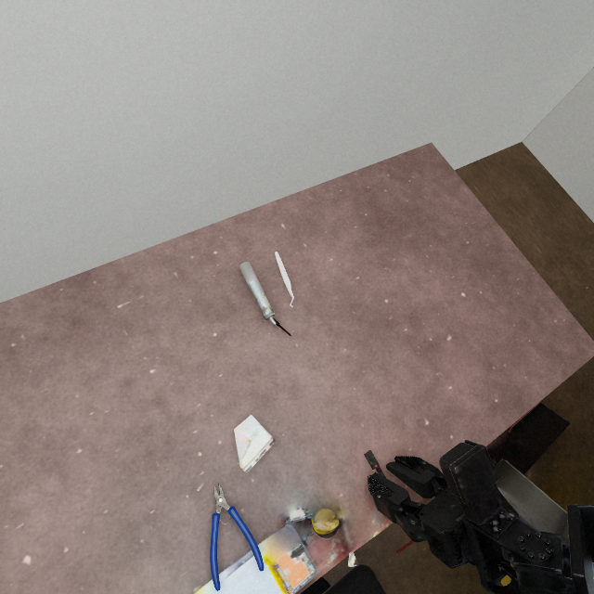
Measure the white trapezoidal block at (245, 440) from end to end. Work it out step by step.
Physical size ≈ 5.8 cm
Endpoints: (234, 428), (261, 457)
Size in pixels = sqrt((261 - 234)^2 + (457 - 428)^2) = 40 px
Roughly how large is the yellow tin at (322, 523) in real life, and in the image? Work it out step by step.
Physical size ≈ 4.0 cm
Endpoints: (311, 523), (338, 523)
Size in pixels = 338 - 311 = 27 px
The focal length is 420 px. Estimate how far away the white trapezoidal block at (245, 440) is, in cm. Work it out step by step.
Depth = focal length * physical size / size in pixels = 420 * 5.8 / 40 = 60.9 cm
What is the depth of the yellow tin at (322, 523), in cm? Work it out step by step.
Depth = focal length * physical size / size in pixels = 420 * 4.0 / 27 = 62.2 cm
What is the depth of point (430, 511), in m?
0.511
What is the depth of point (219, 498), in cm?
58.1
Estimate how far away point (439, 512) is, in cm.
50.5
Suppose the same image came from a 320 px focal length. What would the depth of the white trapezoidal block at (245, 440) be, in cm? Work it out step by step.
Depth = focal length * physical size / size in pixels = 320 * 5.8 / 40 = 46.4 cm
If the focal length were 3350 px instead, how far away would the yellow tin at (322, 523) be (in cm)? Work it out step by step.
Depth = focal length * physical size / size in pixels = 3350 * 4.0 / 27 = 496.3 cm
